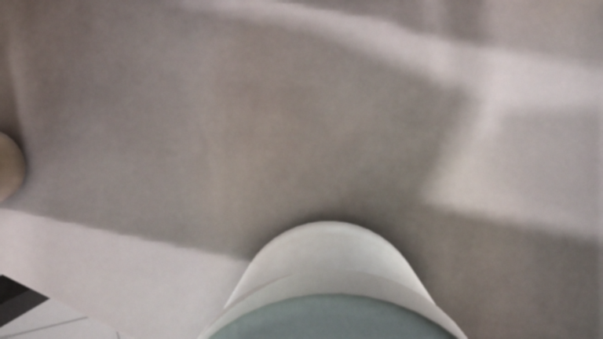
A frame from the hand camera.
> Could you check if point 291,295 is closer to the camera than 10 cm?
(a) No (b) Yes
b
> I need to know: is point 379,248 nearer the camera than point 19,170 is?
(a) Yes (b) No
a
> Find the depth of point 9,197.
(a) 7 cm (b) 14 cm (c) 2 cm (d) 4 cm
b
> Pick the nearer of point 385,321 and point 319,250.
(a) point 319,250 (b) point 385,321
b
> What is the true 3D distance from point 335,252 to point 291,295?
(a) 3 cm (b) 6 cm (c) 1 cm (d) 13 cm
a
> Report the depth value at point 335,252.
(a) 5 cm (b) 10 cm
b
